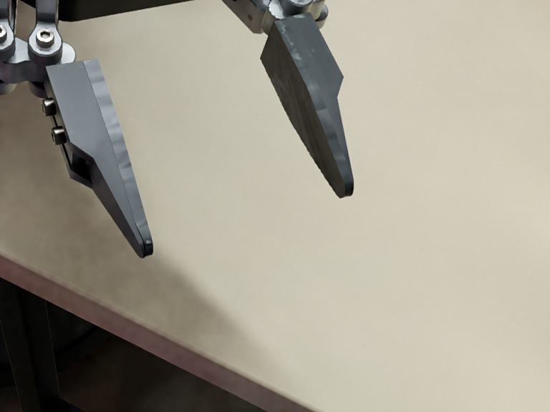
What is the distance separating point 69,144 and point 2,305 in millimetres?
553

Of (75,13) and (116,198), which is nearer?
(116,198)

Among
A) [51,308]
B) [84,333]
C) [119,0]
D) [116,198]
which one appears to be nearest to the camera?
[116,198]

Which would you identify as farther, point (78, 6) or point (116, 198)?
point (78, 6)

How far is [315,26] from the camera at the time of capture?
30.0cm

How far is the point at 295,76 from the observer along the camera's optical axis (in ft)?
0.960

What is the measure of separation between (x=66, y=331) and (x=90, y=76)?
0.827 m

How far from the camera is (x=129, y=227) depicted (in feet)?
0.855

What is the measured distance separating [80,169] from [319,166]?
2.85 inches

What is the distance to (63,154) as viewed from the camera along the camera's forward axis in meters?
0.280

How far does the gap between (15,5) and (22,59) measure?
3.8 centimetres

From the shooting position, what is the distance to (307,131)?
29.4 centimetres

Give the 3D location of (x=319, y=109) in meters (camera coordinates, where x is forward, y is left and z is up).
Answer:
(0.286, -0.013, 0.029)

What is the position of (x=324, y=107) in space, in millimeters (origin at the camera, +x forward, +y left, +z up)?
(286, -15, 30)

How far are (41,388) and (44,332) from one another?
8.8 cm

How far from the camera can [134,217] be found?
260 mm

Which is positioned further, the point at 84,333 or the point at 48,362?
the point at 84,333

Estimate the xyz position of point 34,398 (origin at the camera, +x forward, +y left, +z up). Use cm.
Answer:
(91.7, 23.2, -18.6)

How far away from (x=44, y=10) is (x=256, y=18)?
7.8cm

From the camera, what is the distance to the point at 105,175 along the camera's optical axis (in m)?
0.262

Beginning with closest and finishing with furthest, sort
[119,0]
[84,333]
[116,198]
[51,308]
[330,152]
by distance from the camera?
[116,198], [330,152], [119,0], [51,308], [84,333]

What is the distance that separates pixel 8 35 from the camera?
0.888 feet

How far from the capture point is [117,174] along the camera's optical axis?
0.861 ft
